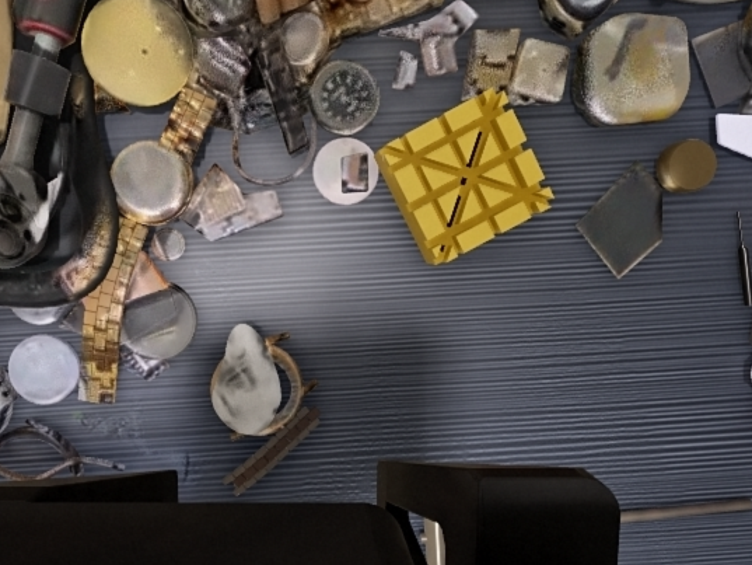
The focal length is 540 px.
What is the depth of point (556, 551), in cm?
7.7
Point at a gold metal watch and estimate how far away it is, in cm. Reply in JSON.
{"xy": [168, 184], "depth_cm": 21.1}
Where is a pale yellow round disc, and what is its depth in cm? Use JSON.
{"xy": [135, 44], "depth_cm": 20.2}
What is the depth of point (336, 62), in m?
0.212
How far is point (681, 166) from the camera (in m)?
0.218
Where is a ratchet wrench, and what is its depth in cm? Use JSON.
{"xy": [7, 195], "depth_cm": 19.1}
